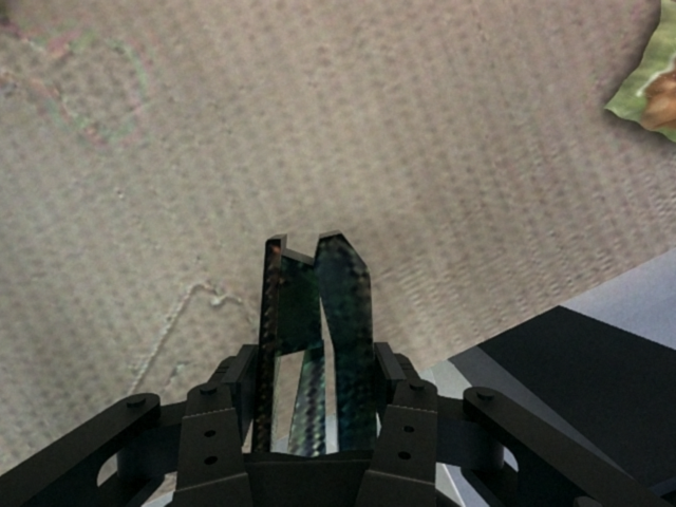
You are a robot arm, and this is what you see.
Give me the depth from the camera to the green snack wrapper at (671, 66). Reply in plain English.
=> That's 7.9 inches.
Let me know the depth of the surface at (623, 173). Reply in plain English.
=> It's 8.9 inches away.
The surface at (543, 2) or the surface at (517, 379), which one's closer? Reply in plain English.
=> That would be the surface at (543, 2).
